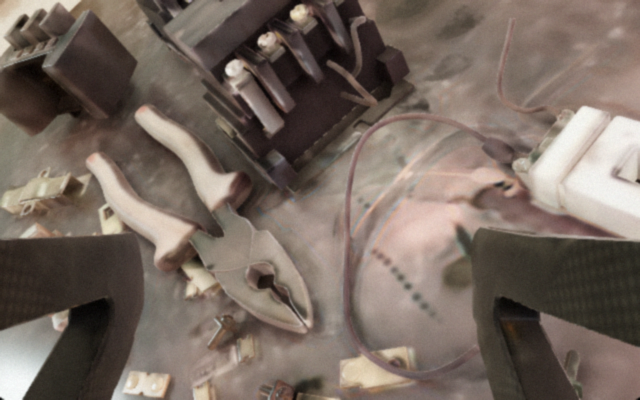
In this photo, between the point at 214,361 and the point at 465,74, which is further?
the point at 465,74

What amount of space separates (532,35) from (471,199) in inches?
3.78

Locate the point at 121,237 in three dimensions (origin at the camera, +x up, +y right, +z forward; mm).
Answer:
(-6, -32, 85)

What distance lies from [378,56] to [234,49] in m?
0.073

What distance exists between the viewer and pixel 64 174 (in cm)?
37.2

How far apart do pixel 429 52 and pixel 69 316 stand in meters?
0.238

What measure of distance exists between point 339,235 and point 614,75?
0.133m

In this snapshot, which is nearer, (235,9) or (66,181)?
(235,9)

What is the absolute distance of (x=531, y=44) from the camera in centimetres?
24.9

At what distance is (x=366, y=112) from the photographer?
0.268 metres

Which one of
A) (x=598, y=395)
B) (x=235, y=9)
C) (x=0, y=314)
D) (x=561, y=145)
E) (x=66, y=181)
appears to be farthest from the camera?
(x=66, y=181)

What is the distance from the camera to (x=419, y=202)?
0.736 ft

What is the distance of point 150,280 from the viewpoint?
0.270 meters

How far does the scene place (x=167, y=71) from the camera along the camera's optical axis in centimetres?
39.4

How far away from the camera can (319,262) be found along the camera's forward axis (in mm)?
229

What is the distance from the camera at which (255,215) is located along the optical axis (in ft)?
0.865

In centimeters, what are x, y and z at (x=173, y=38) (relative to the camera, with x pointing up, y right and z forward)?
(7.1, -6.4, 23.1)
